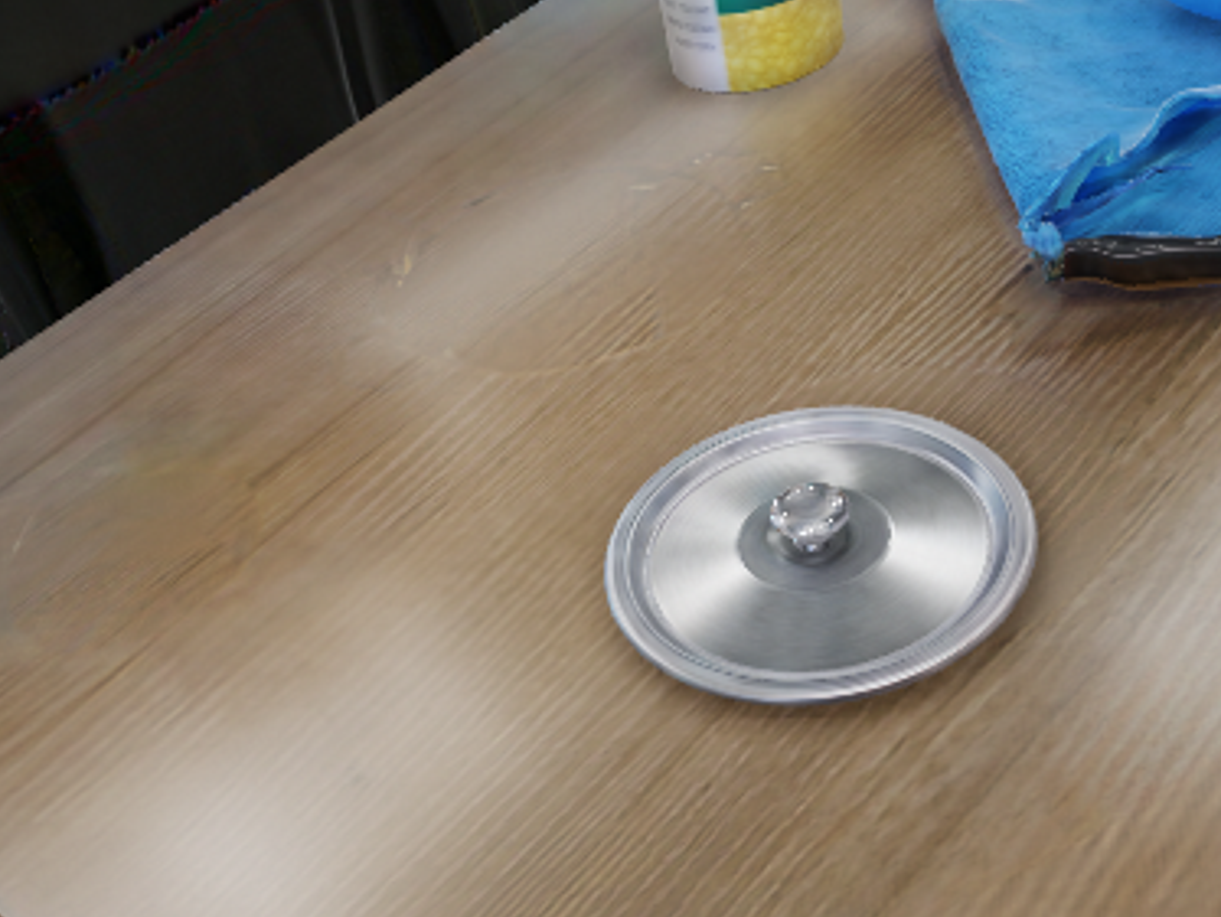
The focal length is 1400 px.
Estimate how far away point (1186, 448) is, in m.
0.327
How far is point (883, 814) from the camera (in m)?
0.273
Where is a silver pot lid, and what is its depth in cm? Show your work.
Location: (768, 595)
Opposite edges: (607, 554), (1034, 554)
Size in the image = 1034 - 607 = 427 px
Physical size ≈ 9.8 cm
Distance = focal length · physical size / size in the image = 1400 · 9.8 / 427 = 32.1 cm
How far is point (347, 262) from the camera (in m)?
0.466
